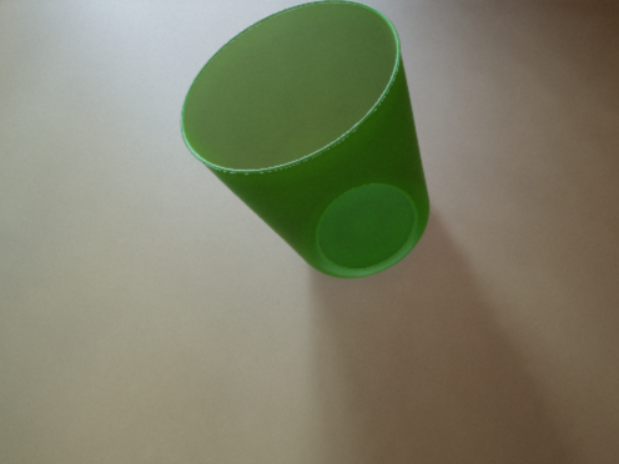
farther target (the point at (132, 337), the point at (428, 353)): The point at (132, 337).
distance camera to the point at (543, 1): 33.4 centimetres.
farther object (the point at (398, 268) | the point at (29, 296)): The point at (29, 296).
sensor-to-green plastic cup at (291, 116) distance: 28.7 centimetres.
farther from camera (the point at (492, 140) vs the point at (409, 59)): The point at (409, 59).
